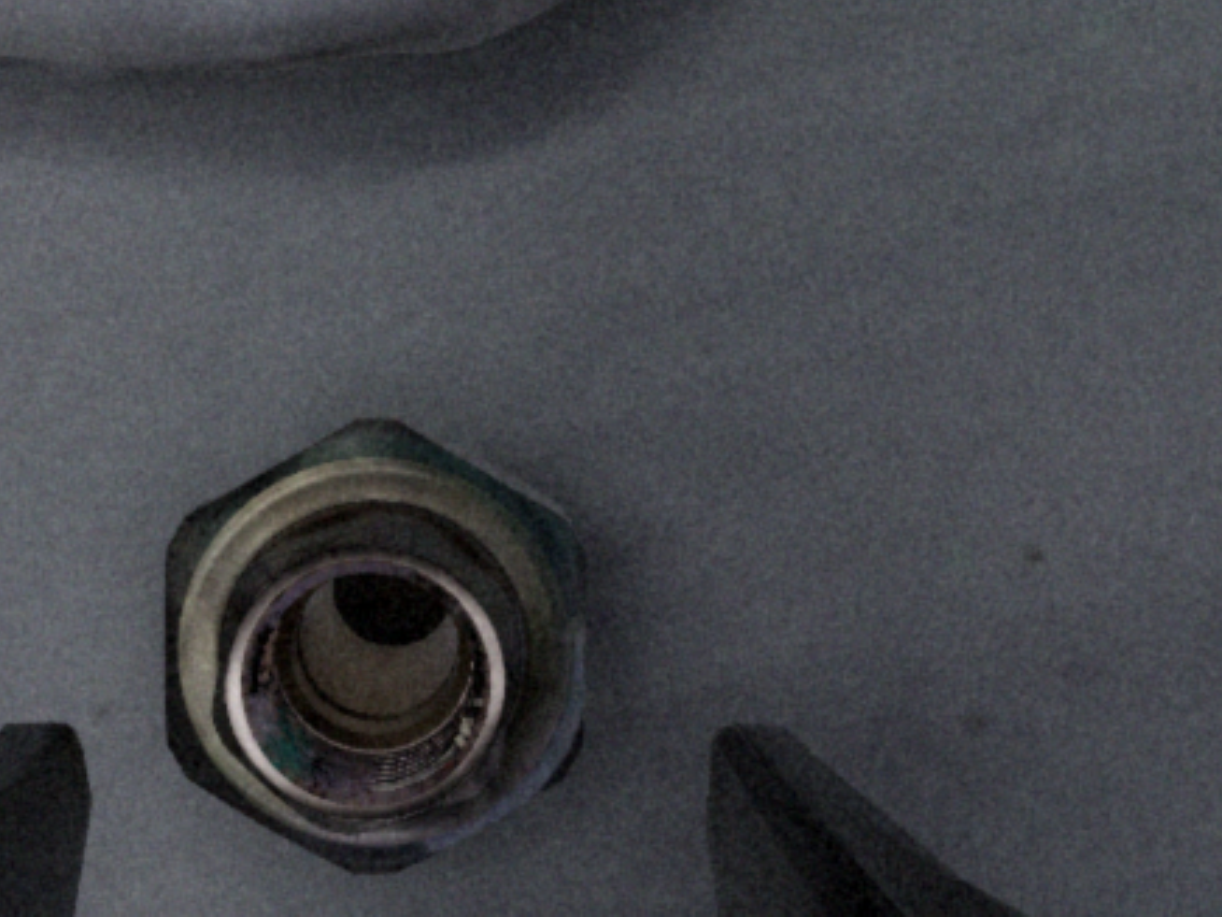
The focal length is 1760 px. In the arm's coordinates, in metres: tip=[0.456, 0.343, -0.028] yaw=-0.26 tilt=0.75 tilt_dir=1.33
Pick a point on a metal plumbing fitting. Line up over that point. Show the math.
Metal plumbing fitting: at (276, 635)
Where the gripper would land: (419, 582)
Gap right in the picture ≈ -0.012 m
Gap up in the picture ≈ 0.002 m
Picture right, in the arm's axes = (cos(yaw), sin(yaw)) = (cos(-0.26), sin(-0.26)) = (0.966, -0.257)
Picture up, in the arm's axes = (-sin(yaw), cos(yaw)) = (0.257, 0.966)
Move = gap right · picture right + gap up · picture up = -0.012 · (0.966, -0.257) + 0.002 · (0.257, 0.966) = (-0.011, 0.005) m
Target = tip + move = (0.456, 0.343) + (-0.011, 0.005) = (0.445, 0.348) m
Length of the move = √((-0.011)² + 0.005²) = 0.012 m
Already lined up (within 0.02 m)? 0.012 < 0.02, so yes
